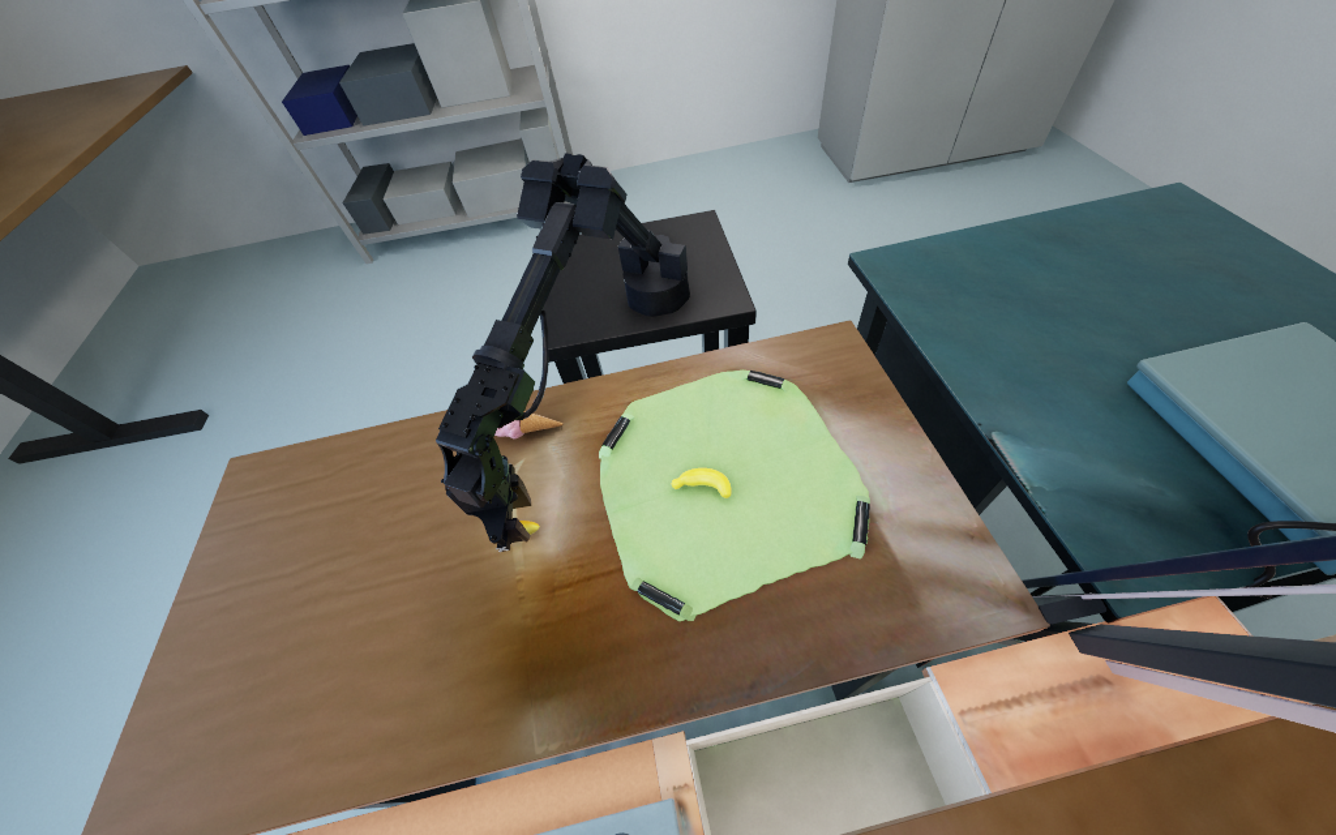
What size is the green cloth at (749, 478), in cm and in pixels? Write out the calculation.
Physical size ≈ 30.1 cm
Endpoints: (611, 530), (838, 445)
Size in the image = √((838 - 611)² + (530 - 445)²) = 242 px
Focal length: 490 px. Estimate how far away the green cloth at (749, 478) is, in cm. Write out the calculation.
Depth = focal length · physical size / size in the image = 490 · 30.1 / 242 = 60.9 cm
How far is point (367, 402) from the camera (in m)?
1.766
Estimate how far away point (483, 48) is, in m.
1.818
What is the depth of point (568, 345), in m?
0.765
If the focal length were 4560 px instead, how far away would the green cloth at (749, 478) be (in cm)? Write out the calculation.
Depth = focal length · physical size / size in the image = 4560 · 30.1 / 242 = 567.2 cm
